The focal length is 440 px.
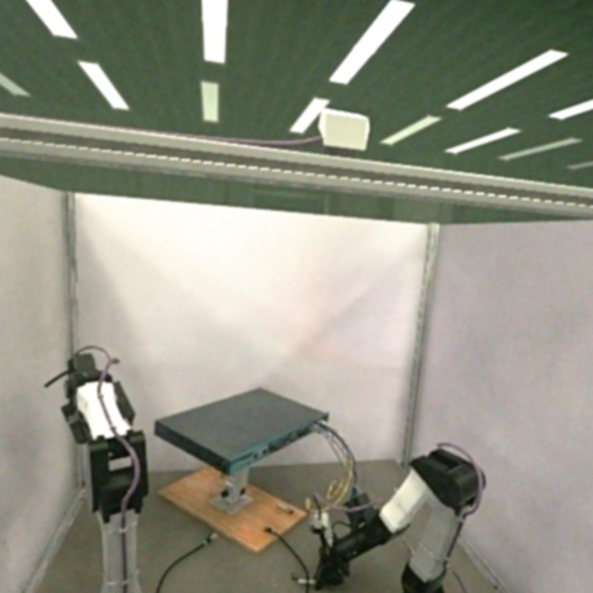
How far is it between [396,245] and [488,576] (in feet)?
3.555

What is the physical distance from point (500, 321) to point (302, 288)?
2.200ft

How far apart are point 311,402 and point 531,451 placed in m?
0.791

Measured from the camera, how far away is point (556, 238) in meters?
1.021

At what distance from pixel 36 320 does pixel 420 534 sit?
4.076 ft

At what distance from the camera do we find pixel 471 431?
131.2 cm

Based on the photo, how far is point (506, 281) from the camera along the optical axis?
1191 mm

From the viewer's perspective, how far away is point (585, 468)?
88.9 centimetres

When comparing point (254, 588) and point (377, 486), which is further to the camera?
point (377, 486)

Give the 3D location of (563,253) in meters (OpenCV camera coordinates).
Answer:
(0.629, -0.101, 0.994)

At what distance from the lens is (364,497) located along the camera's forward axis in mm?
1048

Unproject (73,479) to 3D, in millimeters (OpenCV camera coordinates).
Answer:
(-746, 619, 1495)

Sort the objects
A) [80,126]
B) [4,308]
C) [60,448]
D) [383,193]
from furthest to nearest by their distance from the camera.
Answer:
[60,448] > [4,308] > [383,193] > [80,126]

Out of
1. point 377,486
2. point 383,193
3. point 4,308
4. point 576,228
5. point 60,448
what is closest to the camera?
point 383,193

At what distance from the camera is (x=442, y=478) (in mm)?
815

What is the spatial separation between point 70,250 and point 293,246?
692 millimetres

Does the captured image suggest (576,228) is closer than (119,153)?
No

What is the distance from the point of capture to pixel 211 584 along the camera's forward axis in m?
1.056

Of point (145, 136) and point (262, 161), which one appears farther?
point (262, 161)

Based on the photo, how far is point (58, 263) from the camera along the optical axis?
1.366 meters

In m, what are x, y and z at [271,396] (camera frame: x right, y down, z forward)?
(-0.083, 0.347, 1.496)

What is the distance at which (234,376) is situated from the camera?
5.151 ft

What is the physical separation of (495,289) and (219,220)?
89.6 centimetres
